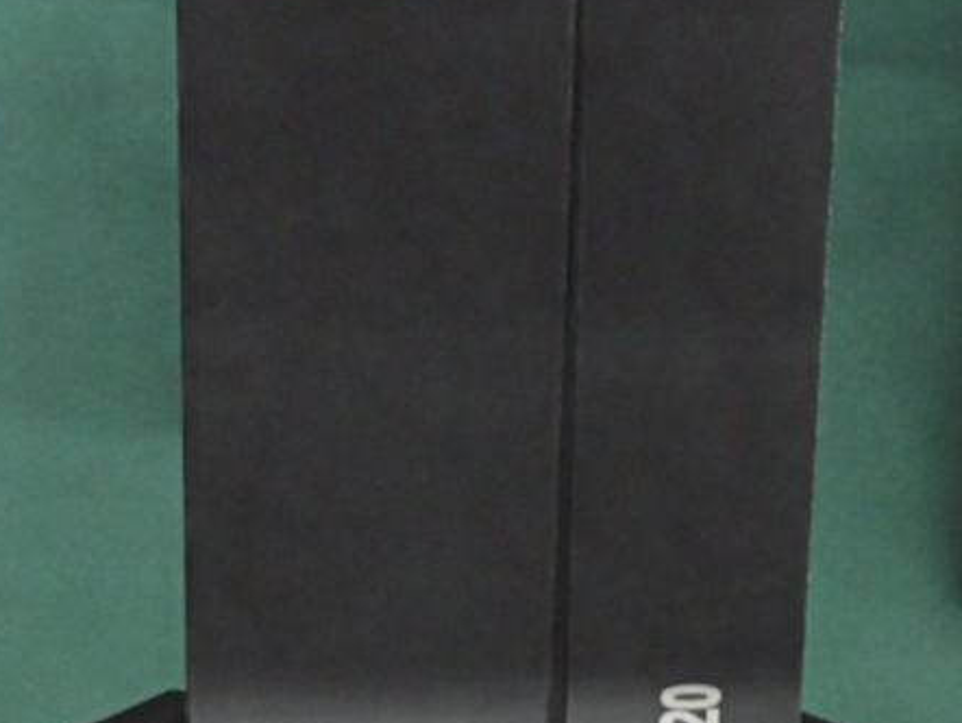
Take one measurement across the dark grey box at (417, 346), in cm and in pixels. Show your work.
Physical size ≈ 3.1 cm
Opposite edges: (181, 346), (569, 346)
Size in pixels = 569 − 181 = 388 px
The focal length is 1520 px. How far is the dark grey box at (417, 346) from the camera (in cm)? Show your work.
Distance from the camera = focal length × physical size ÷ size in pixels = 1520 × 3.1 ÷ 388 = 12.1 cm
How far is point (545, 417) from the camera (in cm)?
12.1
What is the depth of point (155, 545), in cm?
28.5
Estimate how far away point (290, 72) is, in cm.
11.4
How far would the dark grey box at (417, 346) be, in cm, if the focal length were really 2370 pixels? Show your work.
Distance from the camera = focal length × physical size ÷ size in pixels = 2370 × 3.1 ÷ 388 = 18.9 cm
